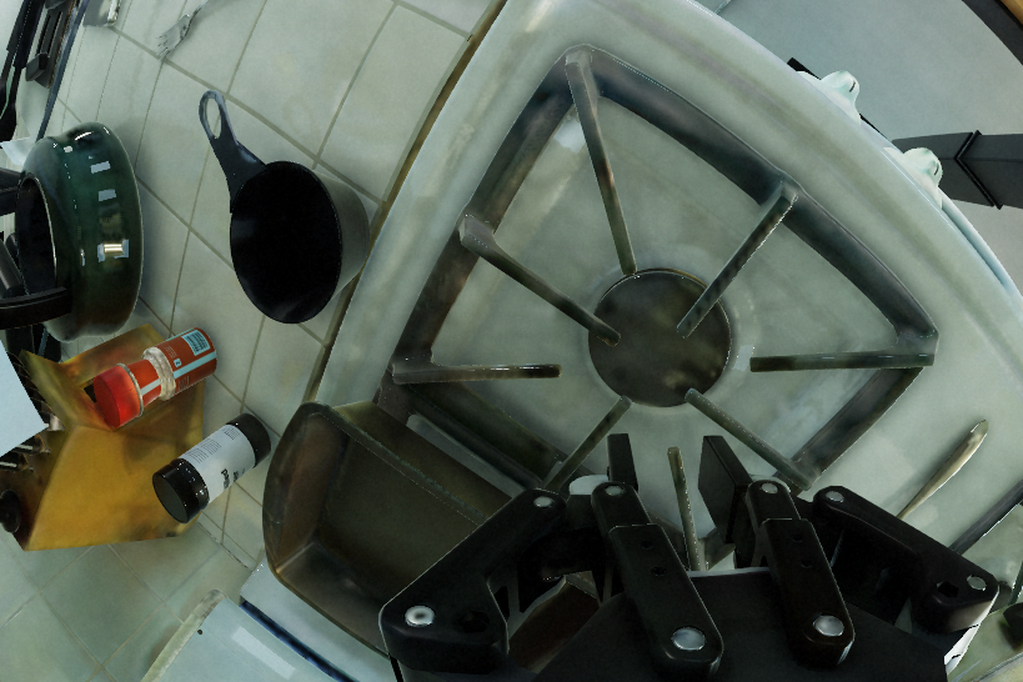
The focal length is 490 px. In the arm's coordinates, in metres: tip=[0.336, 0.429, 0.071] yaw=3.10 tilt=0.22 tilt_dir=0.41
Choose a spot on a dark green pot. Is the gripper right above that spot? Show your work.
Dark green pot: pixel (96, 222)
Going straight down, the gripper lands at: (672, 350)
Offset right in the picture ≈ -0.432 m
Offset up in the picture ≈ 0.103 m
Picture right, in the arm's axes = (cos(yaw), sin(yaw)) = (cos(3.10), sin(3.10)) = (-0.999, 0.042)
Picture up, in the arm's axes = (-sin(yaw), cos(yaw)) = (-0.042, -0.999)
Move = offset right × picture right + offset up × picture up = -0.432 × (-0.999, 0.042) + 0.103 × (-0.042, -0.999) = (0.427, -0.121) m
Target = tip + move = (0.336, 0.429) + (0.427, -0.121) = (0.763, 0.308) m
Length of the move = √(0.427² + (-0.121)²) = 0.444 m
Lined up (within 0.02 m)? 0.444 ≥ 0.02, so no
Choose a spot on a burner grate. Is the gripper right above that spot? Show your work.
Burner grate: pixel (469, 239)
Going straight down, the gripper lands at: (672, 350)
Offset right in the picture ≈ -0.105 m
Offset up in the picture ≈ 0.063 m
Picture right, in the arm's axes = (cos(yaw), sin(yaw)) = (cos(3.10), sin(3.10)) = (-0.999, 0.042)
Picture up, in the arm's axes = (-sin(yaw), cos(yaw)) = (-0.042, -0.999)
Move = offset right × picture right + offset up × picture up = -0.105 × (-0.999, 0.042) + 0.063 × (-0.042, -0.999) = (0.102, -0.067) m
Target = tip + move = (0.336, 0.429) + (0.102, -0.067) = (0.438, 0.362) m
Length of the move = √(0.102² + (-0.067)²) = 0.122 m
Lined up (within 0.02 m)? 0.122 ≥ 0.02, so no
